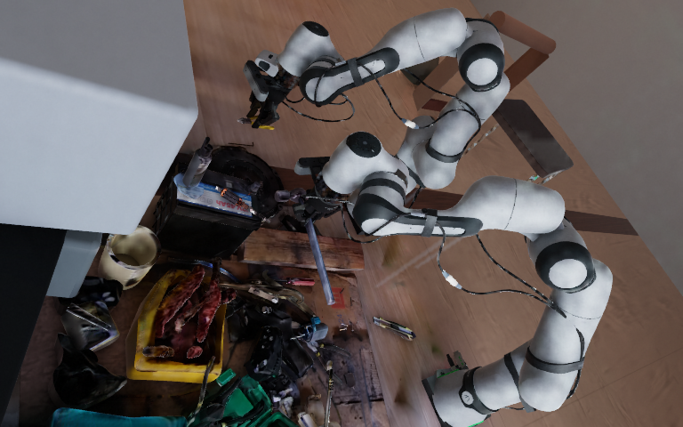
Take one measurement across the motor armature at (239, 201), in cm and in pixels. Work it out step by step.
Actual span ≈ 14.0 cm
Opposite edges: (216, 187), (270, 221)
Span in pixels = √((270 - 216)² + (221 - 187)²) = 64 px
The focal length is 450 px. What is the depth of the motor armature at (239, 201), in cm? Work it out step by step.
Depth = focal length · actual span / span in pixels = 450 · 14.0 / 64 = 98.4 cm
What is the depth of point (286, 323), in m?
1.068
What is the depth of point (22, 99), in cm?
36.8
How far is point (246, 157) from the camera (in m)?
1.316
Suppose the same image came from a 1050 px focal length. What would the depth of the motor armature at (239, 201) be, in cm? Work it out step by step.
Depth = focal length · actual span / span in pixels = 1050 · 14.0 / 64 = 229.7 cm
